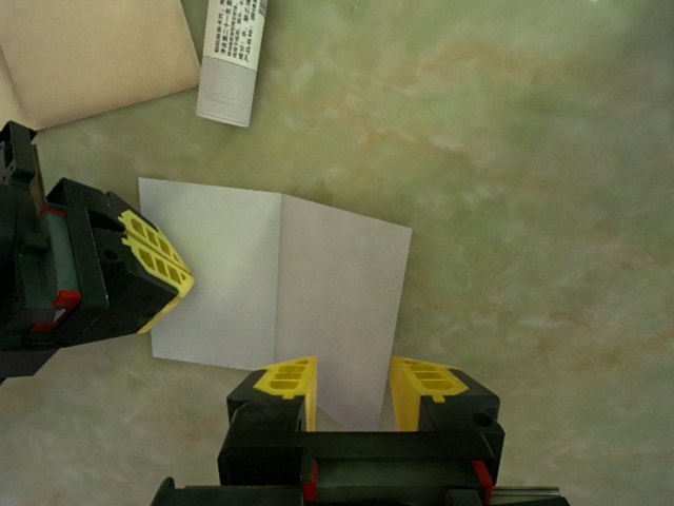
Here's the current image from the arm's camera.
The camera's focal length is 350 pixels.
Input: For a straight-on approach to the glue stick seen at (228, 36), what lateral and vertical repositioning does the gripper need first (millimetres)? Use signs: + is right and down.
Output: (-57, -154)
Input: Determine how far the end effector tips are from the spot at (47, 155). Give it in millimetres.
Output: 215
Input: Approach-axis distance from fingertips to the glue stick seen at (228, 36), please. Give it in millimetres.
Output: 26
Input: From the wrist camera view, how far is the spot at (241, 302) from the fingertips (millimetres)?
Output: 88
Input: Which way is the spot at (616, 299) from the gripper, left or right?
Output: right
Input: How far above or below the gripper's pointing line does the spot at (616, 299) sit in the in-hand camera (millimetres)? Count down as positive.
Output: -21
Input: What's the remaining forward stroke to the spot at (616, 299) (millimetres)?
Output: 36
